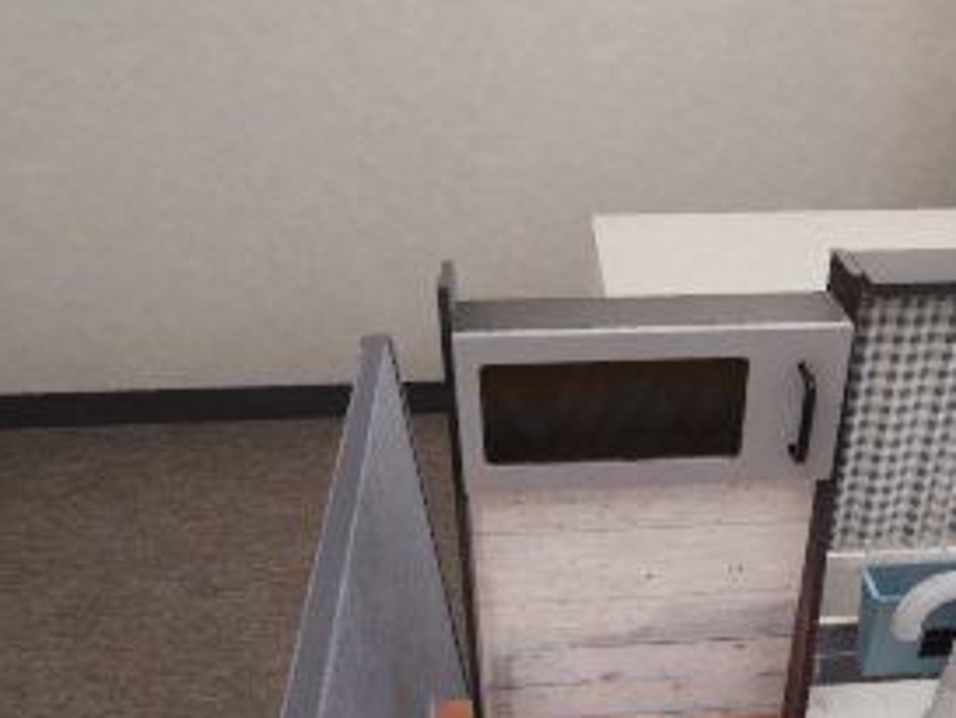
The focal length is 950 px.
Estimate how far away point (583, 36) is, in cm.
217.6
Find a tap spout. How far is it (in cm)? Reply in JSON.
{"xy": [908, 621], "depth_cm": 92.6}
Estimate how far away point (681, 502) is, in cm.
90.0
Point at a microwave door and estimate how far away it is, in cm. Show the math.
Position in the image: (674, 383)
Edges: (459, 413), (843, 398)
Span in pixels = √((843 − 459)² + (413 − 398)²) = 384 px
Actual span ≈ 32.4 cm
Depth = focal length × actual span / span in pixels = 950 × 32.4 / 384 = 80.2 cm
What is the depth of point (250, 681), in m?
1.810
